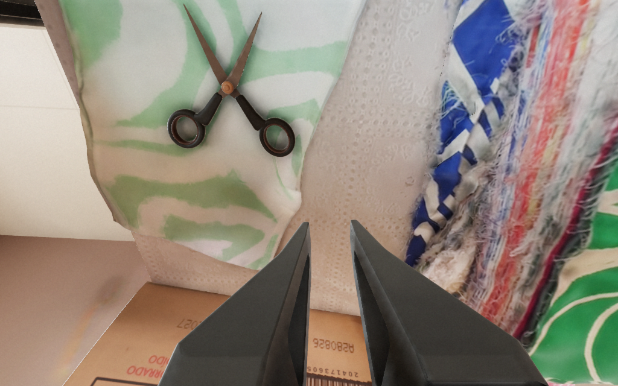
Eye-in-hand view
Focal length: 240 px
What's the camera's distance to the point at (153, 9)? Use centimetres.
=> Approx. 18cm.
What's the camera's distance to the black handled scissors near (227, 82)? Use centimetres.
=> Approx. 19cm.
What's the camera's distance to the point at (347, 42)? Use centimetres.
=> Approx. 19cm.
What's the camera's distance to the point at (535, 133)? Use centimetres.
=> Approx. 17cm.
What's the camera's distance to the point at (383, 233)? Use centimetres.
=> Approx. 29cm.
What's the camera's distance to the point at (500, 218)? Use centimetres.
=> Approx. 20cm.
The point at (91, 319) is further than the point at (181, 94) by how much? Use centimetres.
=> Approx. 78cm.
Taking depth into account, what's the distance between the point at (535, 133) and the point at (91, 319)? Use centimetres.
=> Approx. 147cm.
